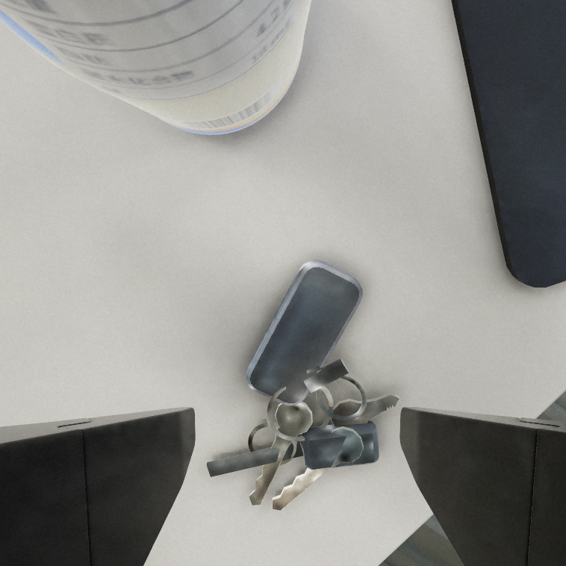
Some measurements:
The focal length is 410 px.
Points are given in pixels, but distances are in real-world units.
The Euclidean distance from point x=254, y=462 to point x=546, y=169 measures 18.3 cm.
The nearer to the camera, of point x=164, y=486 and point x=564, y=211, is point x=164, y=486.
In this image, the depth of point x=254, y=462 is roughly 19.9 cm.
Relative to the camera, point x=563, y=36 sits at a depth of 15.7 cm.
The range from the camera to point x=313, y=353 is 18.3 cm.
